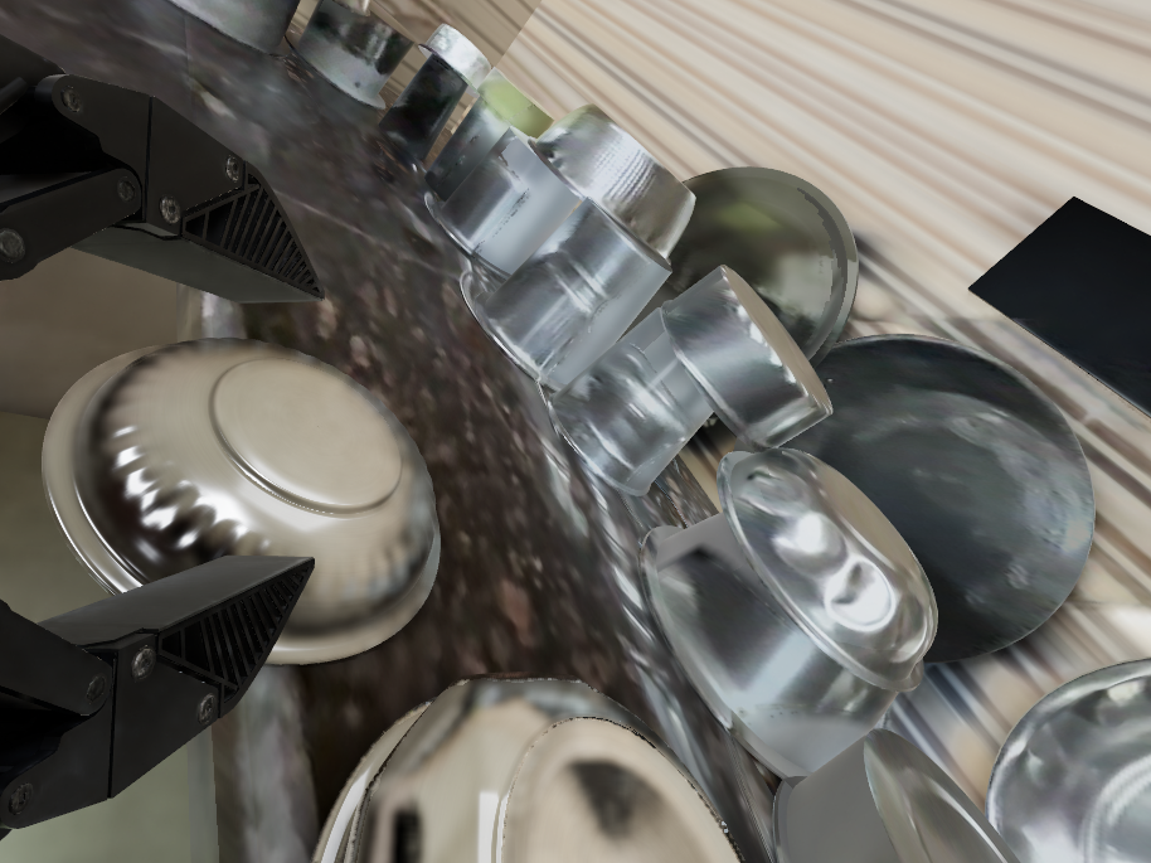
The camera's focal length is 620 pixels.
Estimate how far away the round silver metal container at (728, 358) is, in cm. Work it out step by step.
Physical size ≈ 13.5 cm
Edge pixels: (692, 284), (794, 437)
Size in the image = √((794 − 692)² + (437 − 284)²) = 184 px
Depth = focal length × physical size / size in the image = 620 × 13.5 / 184 = 45.5 cm
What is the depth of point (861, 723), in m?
0.380
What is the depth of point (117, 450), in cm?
21.4
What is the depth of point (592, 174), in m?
0.589
